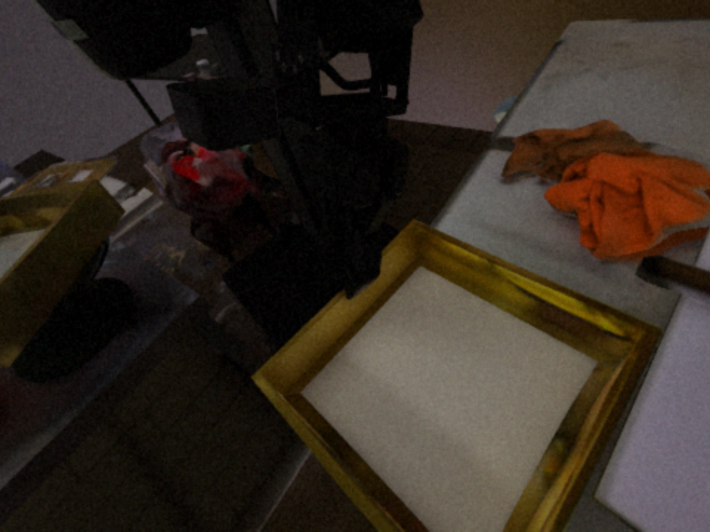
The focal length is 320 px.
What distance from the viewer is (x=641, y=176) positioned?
373 millimetres

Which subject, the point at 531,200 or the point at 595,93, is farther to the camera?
the point at 595,93

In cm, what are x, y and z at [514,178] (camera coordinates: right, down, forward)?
(26.6, -14.6, 52.3)

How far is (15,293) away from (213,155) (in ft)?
3.446

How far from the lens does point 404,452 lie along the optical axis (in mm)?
300

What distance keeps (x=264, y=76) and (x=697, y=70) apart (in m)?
0.849

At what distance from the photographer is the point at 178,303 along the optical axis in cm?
54.1

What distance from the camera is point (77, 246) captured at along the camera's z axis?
451mm

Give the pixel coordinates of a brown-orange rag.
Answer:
(527, 154)

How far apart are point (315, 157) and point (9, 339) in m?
0.395

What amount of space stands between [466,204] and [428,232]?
0.541 ft

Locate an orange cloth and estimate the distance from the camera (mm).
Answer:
(632, 207), 368 mm

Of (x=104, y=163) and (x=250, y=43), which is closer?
(x=250, y=43)

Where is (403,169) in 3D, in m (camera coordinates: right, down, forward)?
(0.042, -0.082, 0.270)

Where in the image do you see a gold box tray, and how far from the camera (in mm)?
(11,260), 508 mm

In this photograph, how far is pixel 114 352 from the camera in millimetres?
507

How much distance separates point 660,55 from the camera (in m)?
0.647

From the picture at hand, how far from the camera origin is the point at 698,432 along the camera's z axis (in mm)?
164

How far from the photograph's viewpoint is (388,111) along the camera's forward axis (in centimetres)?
25.8

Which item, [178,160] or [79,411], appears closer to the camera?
[79,411]
